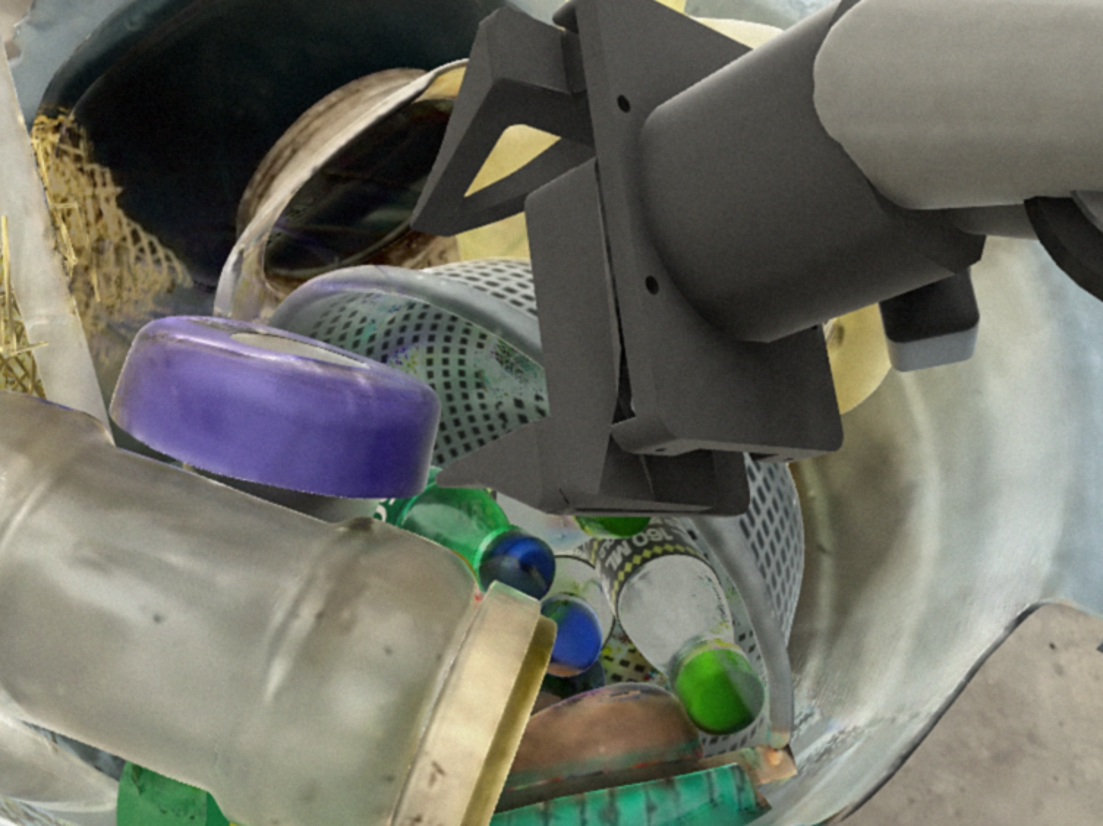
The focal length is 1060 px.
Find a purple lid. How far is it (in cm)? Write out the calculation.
Location: (317, 399)
Endpoints: (121, 369), (433, 447)
Apparent span = √((433 - 121)² + (447 - 369)²) = 322 px
True span ≈ 9.9 cm
Distance = focal length · true span / apparent span = 1060 · 9.9 / 322 = 32.6 cm
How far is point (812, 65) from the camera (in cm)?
18.8
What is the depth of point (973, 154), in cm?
16.0
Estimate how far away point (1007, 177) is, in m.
0.158
